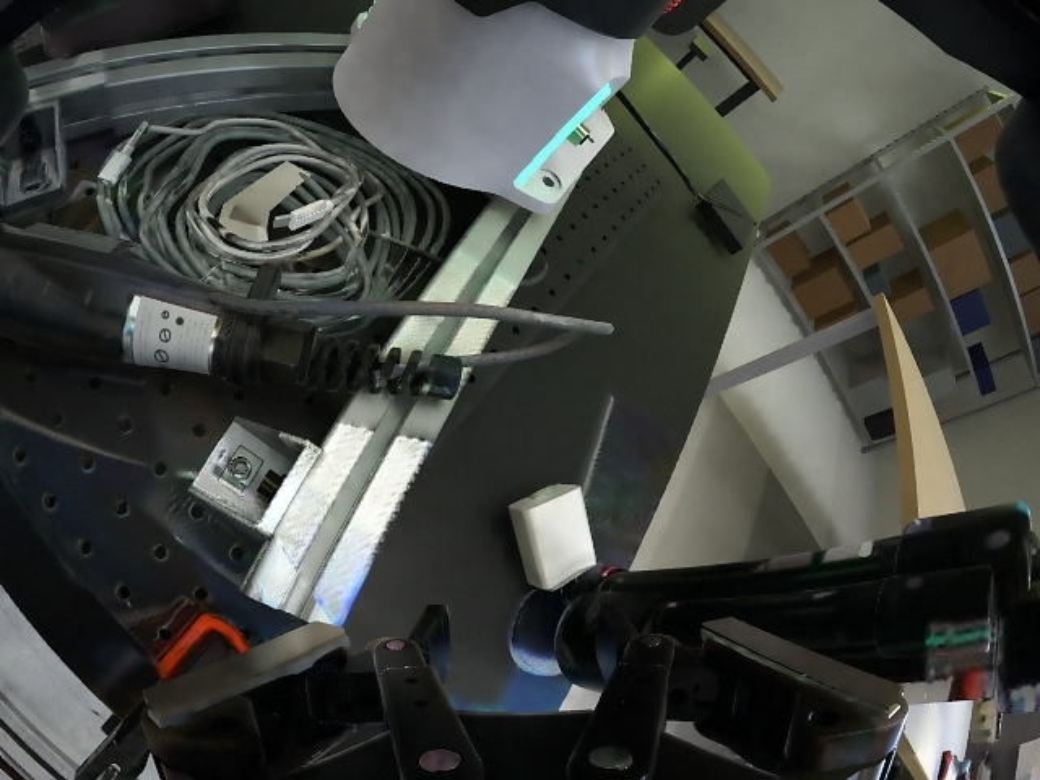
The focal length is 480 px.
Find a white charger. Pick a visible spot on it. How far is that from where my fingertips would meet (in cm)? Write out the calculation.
Where the fingertips would meet: at (521, 629), depth ≈ 15.3 cm
White charger: at (545, 522), depth ≈ 23.7 cm
Forward = object depth - fingertip depth = 23.7 - 15.3 = 8.4 cm
Right of the fingertips ≈ 1.2 cm
Down from the fingertips ≈ -1.6 cm
Distance = √(forward² + right² + down²) = √(8.4² + 1.2² + (-1.6)²) = 8.6 cm
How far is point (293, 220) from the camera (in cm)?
20.6
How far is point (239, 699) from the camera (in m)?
0.07
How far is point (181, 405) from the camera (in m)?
0.17
